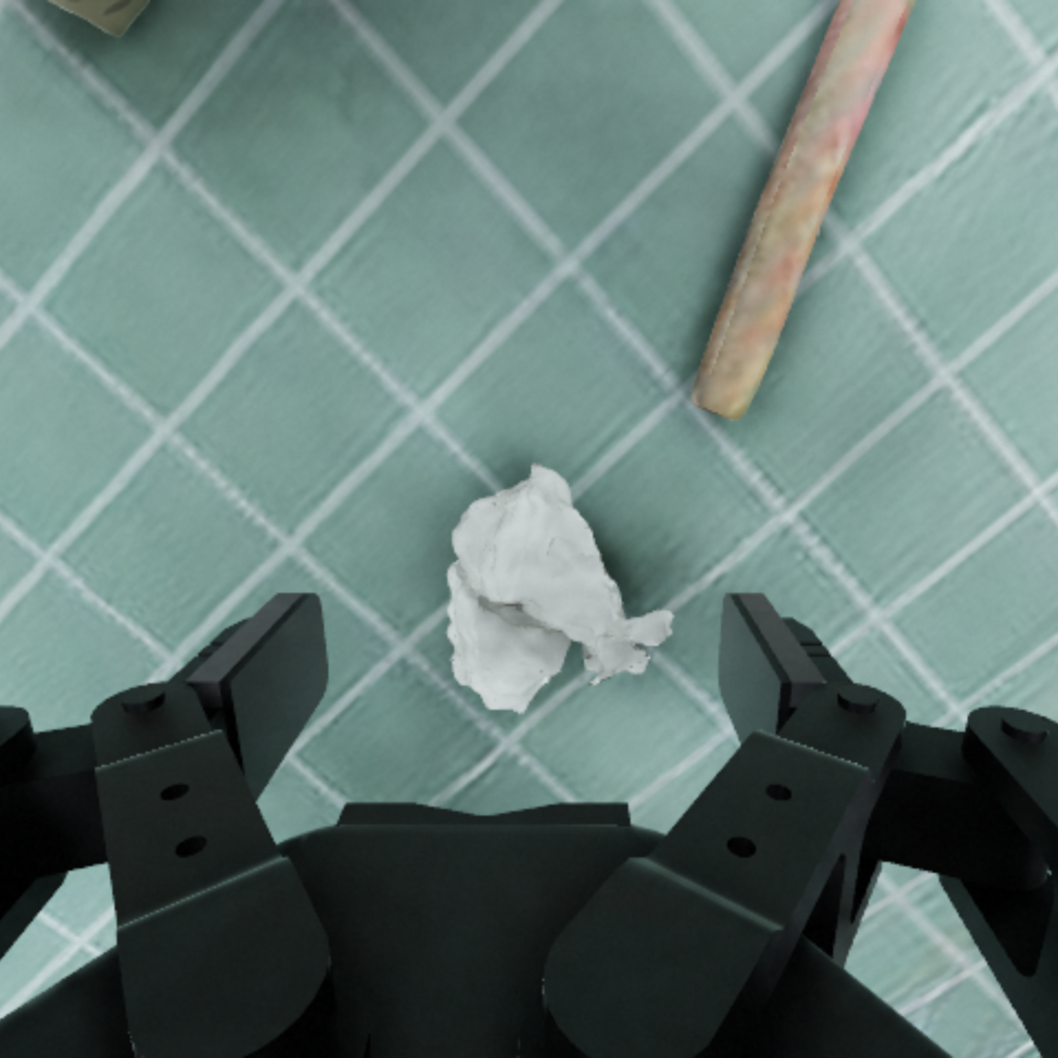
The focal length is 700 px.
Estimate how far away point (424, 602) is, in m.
0.179
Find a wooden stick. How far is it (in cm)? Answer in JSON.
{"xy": [741, 331], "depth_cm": 14.7}
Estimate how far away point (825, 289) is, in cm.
15.6
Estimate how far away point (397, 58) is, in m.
0.145
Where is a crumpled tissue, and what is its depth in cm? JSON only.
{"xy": [527, 576], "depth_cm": 14.2}
